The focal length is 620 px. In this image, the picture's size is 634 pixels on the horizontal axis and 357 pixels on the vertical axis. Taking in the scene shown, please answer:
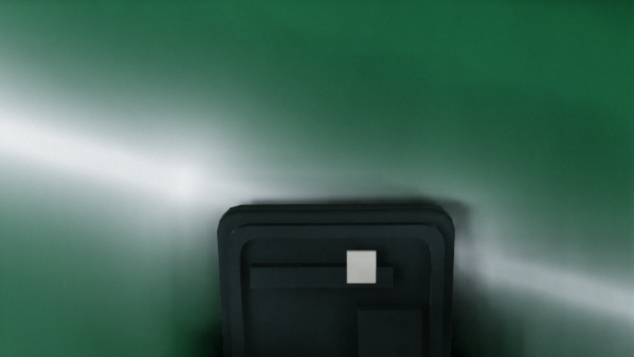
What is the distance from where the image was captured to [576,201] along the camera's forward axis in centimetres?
10.7

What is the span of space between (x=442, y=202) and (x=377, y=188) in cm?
1.2

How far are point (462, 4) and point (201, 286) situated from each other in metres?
0.066

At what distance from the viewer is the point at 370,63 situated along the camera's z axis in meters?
0.103

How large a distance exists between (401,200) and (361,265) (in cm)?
1.4

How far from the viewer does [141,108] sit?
0.346ft

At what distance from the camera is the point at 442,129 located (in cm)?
10.5

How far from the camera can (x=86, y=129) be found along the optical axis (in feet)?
0.349

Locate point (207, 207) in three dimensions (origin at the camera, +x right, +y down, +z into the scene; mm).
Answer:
(-19, 5, 109)

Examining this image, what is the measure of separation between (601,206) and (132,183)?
8.1 centimetres

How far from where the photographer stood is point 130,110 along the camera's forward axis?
10.5 cm

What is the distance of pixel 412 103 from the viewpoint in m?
0.104

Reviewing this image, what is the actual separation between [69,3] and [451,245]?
2.91 inches

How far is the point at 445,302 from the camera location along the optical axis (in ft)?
0.345

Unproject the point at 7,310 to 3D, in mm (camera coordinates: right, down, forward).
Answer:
(-57, 24, 114)

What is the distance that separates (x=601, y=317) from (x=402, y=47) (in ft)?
0.196

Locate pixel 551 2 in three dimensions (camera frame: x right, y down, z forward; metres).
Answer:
(0.037, -0.028, 0.100)

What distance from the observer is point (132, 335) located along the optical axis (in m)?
0.115
